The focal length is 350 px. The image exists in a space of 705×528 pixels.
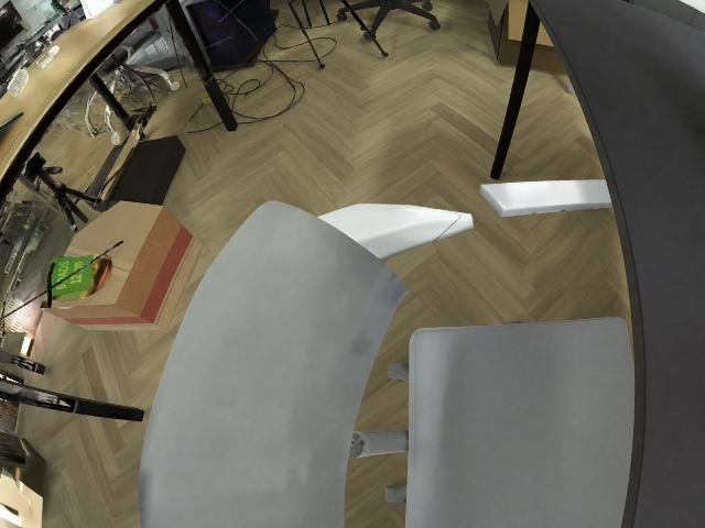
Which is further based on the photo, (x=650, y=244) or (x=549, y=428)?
(x=549, y=428)

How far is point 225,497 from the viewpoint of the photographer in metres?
0.231

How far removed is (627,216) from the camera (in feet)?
0.945

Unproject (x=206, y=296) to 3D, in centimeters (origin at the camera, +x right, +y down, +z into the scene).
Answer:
(-11.1, 2.5, 25.0)

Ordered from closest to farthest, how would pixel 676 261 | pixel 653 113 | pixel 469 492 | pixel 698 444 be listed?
pixel 698 444
pixel 676 261
pixel 653 113
pixel 469 492

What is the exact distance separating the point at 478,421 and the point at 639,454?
0.316 metres

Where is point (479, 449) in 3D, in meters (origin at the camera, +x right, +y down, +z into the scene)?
(0.201, 0.294, 0.477)

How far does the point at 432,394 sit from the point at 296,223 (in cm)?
37.6

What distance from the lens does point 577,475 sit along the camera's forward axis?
16.61 inches

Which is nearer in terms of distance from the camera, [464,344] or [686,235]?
[686,235]

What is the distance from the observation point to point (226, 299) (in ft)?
0.864

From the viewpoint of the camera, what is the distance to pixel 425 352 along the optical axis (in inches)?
22.09

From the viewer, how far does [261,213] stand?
10.97 inches

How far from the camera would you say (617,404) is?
457mm

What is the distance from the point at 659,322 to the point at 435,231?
0.870 ft

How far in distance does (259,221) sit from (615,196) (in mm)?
370

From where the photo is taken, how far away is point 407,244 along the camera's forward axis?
413mm

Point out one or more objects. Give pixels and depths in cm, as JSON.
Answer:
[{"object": "grey chair", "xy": [227, 386], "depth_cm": 25.9}]
